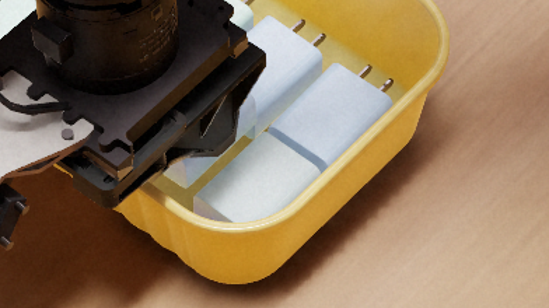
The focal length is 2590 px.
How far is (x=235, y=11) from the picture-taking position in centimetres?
121.7

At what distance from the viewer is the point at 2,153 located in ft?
3.38

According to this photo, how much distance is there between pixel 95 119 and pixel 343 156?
123 mm

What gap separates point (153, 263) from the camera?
1165 mm

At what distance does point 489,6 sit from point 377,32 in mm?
75

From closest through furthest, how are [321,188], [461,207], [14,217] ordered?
[14,217] < [321,188] < [461,207]

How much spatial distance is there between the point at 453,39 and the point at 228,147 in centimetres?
13.5

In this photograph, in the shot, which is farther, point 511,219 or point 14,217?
point 511,219

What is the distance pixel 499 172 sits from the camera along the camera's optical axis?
119.5 cm

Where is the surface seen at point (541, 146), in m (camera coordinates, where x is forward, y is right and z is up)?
(1.204, 0.124, 0.004)

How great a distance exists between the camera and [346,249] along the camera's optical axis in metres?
1.17

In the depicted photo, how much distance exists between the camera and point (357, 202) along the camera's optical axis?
3.889 feet

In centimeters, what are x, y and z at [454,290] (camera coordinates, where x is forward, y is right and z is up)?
(115.8, 8.0, -6.1)

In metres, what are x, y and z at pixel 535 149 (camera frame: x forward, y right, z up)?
(1.203, 0.121, 0.002)

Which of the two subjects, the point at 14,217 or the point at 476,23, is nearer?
the point at 14,217

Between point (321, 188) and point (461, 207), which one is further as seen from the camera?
point (461, 207)

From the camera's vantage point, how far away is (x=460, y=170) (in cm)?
119.6

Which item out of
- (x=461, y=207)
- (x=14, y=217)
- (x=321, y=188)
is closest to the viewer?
(x=14, y=217)

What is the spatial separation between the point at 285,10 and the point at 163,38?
0.20m

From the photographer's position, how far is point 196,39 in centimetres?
107.8

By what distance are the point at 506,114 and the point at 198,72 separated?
0.20 metres

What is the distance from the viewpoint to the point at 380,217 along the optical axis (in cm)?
118.1

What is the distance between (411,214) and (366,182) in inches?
0.99
